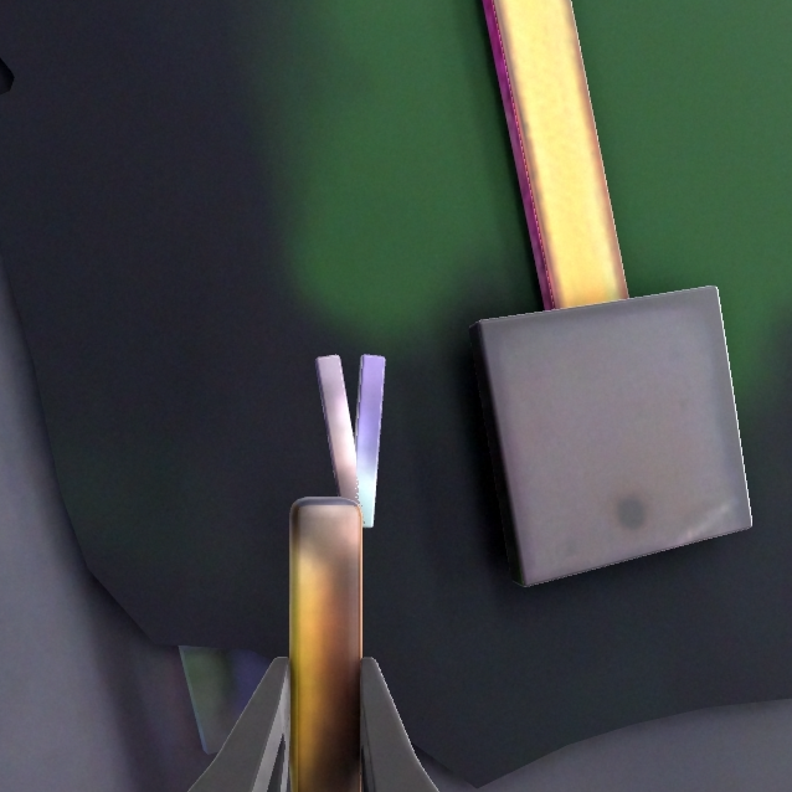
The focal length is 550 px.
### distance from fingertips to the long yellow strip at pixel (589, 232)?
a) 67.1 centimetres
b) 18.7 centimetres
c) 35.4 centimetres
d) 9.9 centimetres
b

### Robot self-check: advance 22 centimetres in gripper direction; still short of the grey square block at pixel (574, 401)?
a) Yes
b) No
b

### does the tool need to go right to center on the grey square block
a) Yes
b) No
a

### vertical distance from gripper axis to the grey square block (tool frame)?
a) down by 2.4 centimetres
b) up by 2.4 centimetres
b

